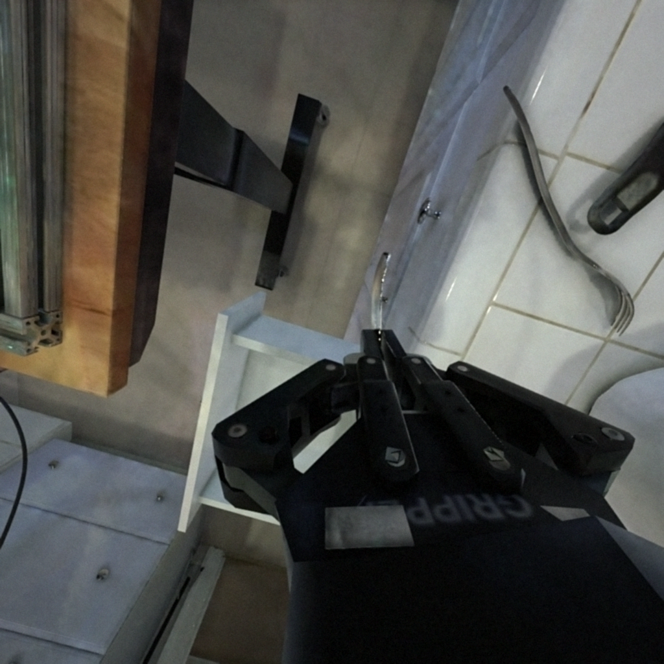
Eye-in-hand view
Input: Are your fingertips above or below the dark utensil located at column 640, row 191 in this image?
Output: Below.
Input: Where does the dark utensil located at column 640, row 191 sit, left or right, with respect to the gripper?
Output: Right.
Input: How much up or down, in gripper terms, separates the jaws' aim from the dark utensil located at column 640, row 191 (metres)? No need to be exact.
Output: Up: 0.09 m.
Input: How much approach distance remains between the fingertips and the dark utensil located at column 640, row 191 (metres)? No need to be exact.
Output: 0.04 m.
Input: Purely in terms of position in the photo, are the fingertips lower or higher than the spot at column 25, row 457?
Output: Higher.
